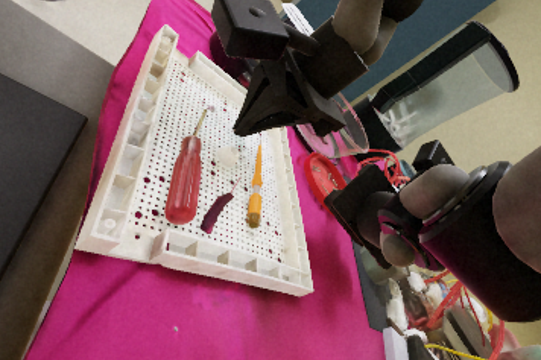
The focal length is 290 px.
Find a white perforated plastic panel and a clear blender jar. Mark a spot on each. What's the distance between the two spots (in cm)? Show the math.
White perforated plastic panel: at (245, 263), depth ≈ 23.0 cm
Clear blender jar: at (439, 75), depth ≈ 56.6 cm
Gap across the image ≈ 39.2 cm
Depth gap = 56.6 - 23.0 = 33.6 cm
Total distance = √(gap across the image² + depth gap²) = √(39.2² + 33.6²) = 51.6 cm
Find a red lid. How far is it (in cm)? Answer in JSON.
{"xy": [325, 164], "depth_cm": 48.4}
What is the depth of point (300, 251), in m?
0.288
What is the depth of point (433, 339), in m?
0.421
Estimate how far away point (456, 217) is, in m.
0.137
